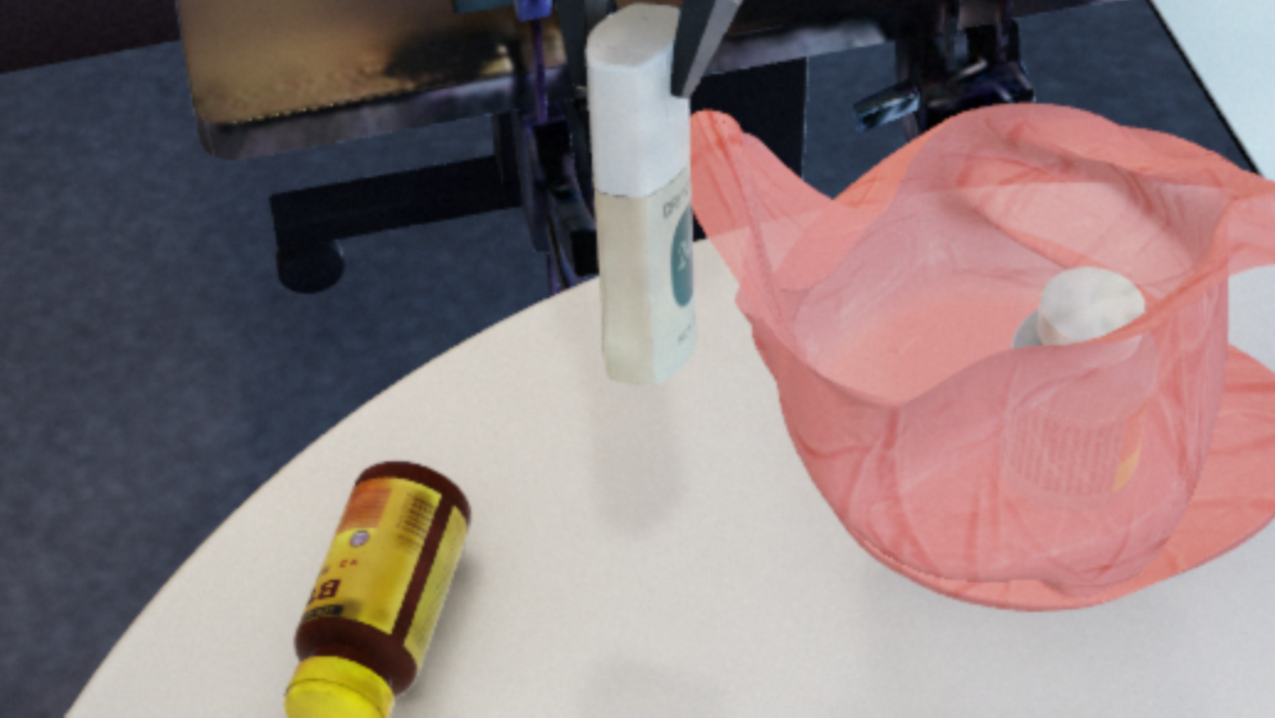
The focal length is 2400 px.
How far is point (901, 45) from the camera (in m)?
1.261
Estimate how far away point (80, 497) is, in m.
2.372
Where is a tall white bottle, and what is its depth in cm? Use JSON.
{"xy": [642, 294], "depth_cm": 77.2}
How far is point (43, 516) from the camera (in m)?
2.358
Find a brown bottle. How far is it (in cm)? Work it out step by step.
Position in the image: (356, 615)
Edges: (328, 550), (446, 595)
Size in pixels = sqrt((446 - 328)^2 + (595 - 550)^2) = 126 px
Actual size ≈ 4.9 cm
Depth = focal length * actual size / size in pixels = 2400 * 4.9 / 126 = 93.3 cm
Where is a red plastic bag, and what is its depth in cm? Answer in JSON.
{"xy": [1177, 420], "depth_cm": 88.0}
